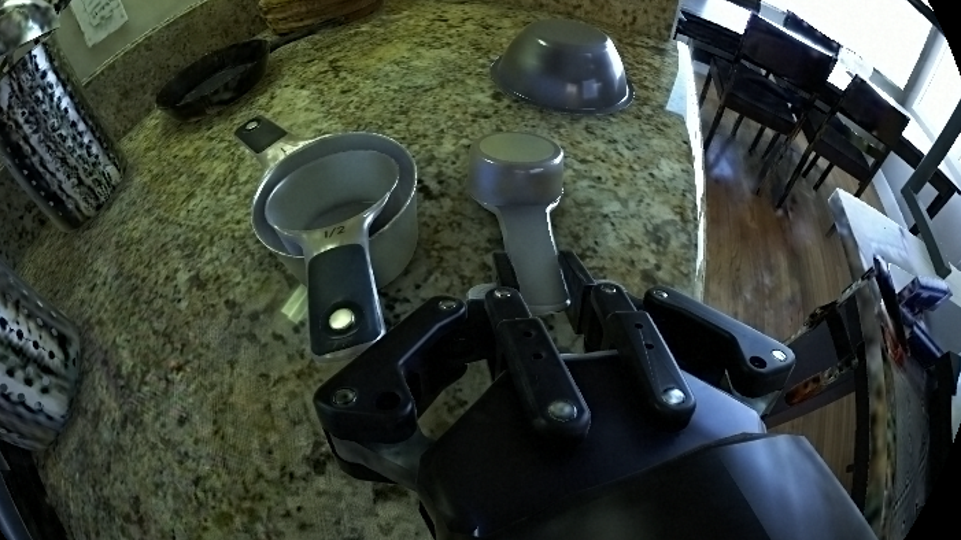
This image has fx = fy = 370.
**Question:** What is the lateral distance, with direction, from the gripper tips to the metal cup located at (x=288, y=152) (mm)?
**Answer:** left 130

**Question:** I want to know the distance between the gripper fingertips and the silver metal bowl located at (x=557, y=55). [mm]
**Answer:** 196

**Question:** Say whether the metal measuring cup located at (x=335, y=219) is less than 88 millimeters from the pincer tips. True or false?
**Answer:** false

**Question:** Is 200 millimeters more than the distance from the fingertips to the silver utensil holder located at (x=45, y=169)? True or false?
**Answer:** false

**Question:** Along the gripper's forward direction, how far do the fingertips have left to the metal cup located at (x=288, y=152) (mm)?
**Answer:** 44

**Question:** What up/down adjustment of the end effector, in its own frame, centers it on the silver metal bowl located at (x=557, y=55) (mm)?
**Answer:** up 119

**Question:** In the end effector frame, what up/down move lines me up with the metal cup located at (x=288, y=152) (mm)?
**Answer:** up 51

